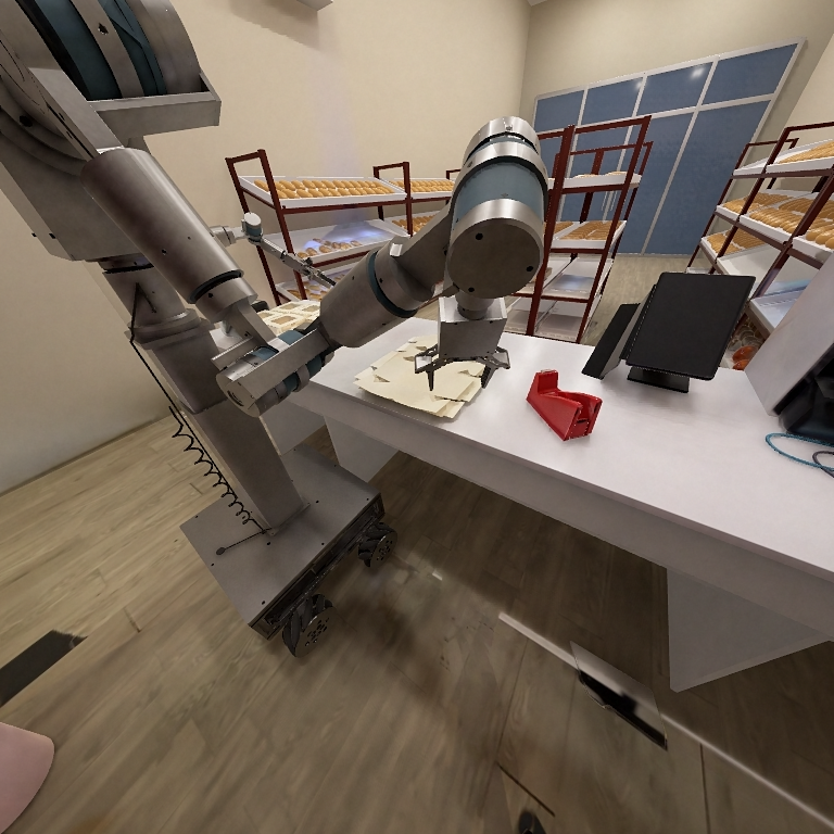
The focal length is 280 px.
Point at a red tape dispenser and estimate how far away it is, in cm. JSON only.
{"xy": [578, 407], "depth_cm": 56.4}
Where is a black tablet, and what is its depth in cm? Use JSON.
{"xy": [644, 336], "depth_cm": 67.0}
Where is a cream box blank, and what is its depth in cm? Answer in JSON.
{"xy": [400, 380], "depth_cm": 81.9}
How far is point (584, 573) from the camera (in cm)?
118.3
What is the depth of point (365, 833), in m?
0.727
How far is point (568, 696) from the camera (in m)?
0.901
